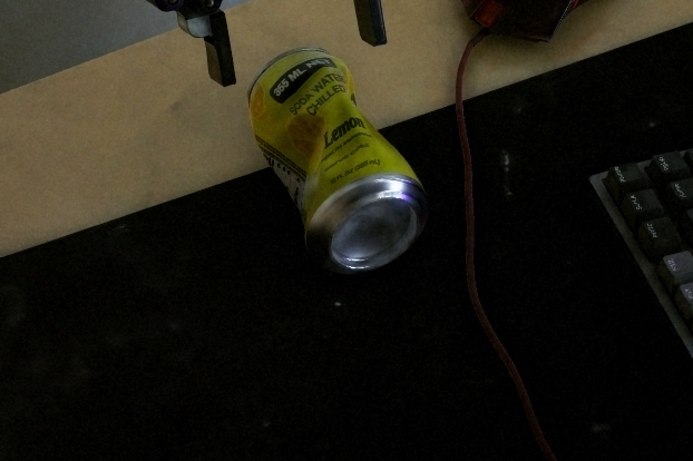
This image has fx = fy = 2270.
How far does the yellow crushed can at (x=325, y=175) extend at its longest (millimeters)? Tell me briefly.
around 126 millimetres
